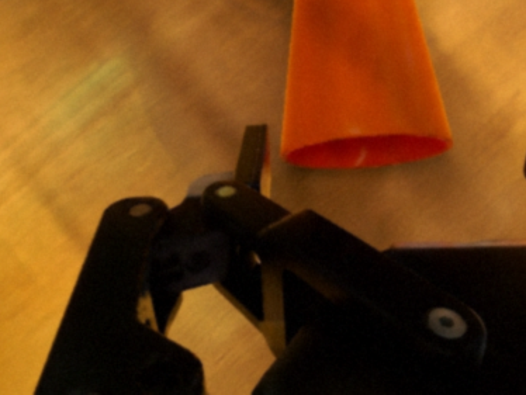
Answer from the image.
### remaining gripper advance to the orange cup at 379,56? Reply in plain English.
Along the tool axis, the orange cup at 379,56 sits beyond the tool tip by 3.9 cm.

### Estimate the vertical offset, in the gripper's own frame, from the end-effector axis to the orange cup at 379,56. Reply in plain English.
The up/down move of the end effector in its own frame that lines it up with the orange cup at 379,56 is 1.5 cm up.

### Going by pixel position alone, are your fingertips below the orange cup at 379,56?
Yes.

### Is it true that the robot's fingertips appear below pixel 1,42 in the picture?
Yes.

